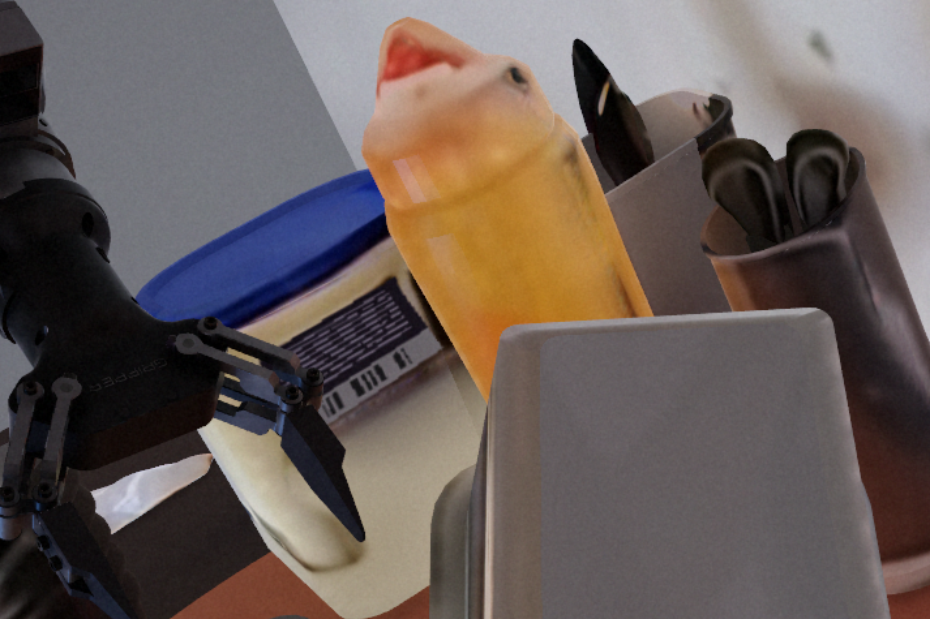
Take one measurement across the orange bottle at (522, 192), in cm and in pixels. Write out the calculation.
Actual span ≈ 7.7 cm
Opposite edges: (401, 256), (589, 157)
Span in pixels = √((589 − 401)² + (256 − 157)²) = 212 px
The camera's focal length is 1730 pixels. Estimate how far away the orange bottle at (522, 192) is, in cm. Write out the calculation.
Depth = focal length × actual span ÷ span in pixels = 1730 × 7.7 ÷ 212 = 62.8 cm
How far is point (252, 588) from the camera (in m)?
1.008
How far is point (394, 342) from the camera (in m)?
0.863
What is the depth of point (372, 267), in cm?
85.6
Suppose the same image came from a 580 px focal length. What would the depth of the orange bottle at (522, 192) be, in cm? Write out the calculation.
Depth = focal length × actual span ÷ span in pixels = 580 × 7.7 ÷ 212 = 21.1 cm
